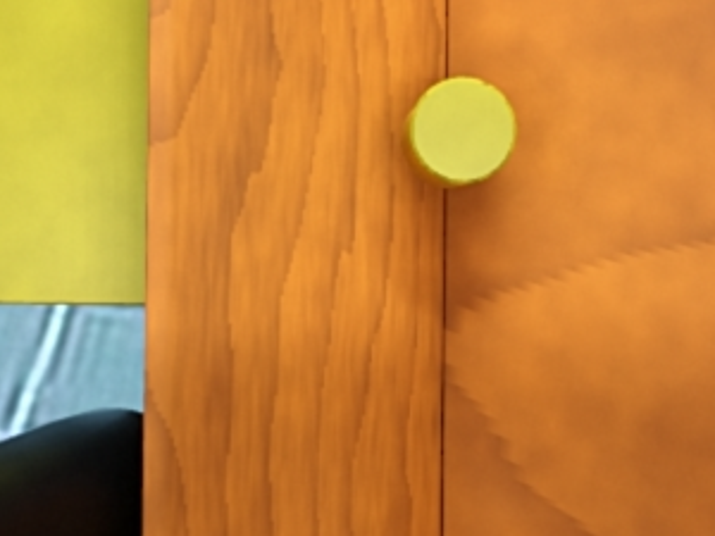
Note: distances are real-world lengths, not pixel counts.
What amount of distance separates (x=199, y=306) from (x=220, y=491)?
16 mm

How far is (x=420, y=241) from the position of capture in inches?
3.98

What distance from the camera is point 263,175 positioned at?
93 mm

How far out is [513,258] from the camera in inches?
3.91

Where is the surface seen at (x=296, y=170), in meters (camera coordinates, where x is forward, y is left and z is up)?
(0.094, 0.006, 0.009)

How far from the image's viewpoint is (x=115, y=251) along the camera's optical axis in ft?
0.32

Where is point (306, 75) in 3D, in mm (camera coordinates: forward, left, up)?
(94, 5, 18)

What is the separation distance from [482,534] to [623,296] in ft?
0.09

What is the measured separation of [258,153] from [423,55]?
20mm

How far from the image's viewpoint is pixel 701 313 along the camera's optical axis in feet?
0.30

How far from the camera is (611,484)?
96mm

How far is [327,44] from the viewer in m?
0.10

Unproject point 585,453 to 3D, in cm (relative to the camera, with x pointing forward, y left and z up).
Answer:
(9.7, -2.1, -1.7)

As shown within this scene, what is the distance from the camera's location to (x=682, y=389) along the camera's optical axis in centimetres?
9.3

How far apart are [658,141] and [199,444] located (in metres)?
0.05

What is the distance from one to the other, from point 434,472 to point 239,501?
21mm

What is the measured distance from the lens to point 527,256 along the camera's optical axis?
99mm
